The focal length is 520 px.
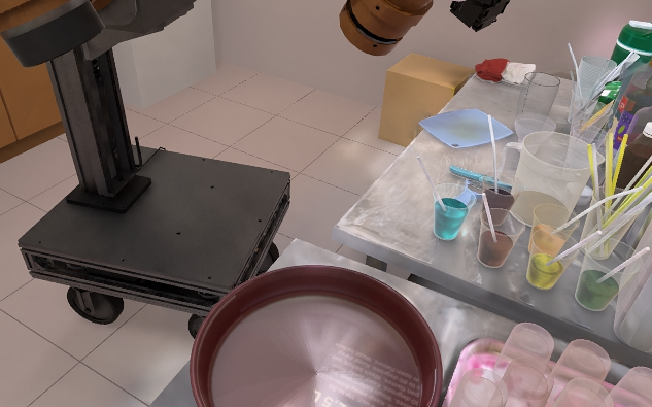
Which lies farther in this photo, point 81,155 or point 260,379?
point 81,155

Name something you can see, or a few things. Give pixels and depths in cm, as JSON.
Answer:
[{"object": "cup", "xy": [545, 245], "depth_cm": 86.3}, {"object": "red towel", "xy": [492, 65], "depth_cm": 157.8}]

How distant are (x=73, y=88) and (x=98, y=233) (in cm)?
39.0

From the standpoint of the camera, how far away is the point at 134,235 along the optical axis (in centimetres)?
142.3

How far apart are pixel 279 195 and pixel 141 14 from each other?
71.8cm

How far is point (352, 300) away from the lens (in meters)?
0.804

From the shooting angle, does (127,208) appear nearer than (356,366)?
No

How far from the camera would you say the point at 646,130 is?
2.832 feet

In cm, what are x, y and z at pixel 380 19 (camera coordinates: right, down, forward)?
(5.8, -19.7, 55.7)

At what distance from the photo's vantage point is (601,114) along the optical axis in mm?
1169

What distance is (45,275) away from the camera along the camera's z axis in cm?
144.1

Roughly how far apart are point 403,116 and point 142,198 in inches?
57.05

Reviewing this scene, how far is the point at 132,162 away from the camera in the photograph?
1562 mm

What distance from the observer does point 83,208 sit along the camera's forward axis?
1.504m

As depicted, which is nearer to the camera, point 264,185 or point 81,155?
point 81,155

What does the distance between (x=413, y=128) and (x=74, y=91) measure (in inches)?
65.90

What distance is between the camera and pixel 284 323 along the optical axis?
76.6 centimetres

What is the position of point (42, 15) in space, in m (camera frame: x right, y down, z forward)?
(-0.351, -0.233, 0.647)
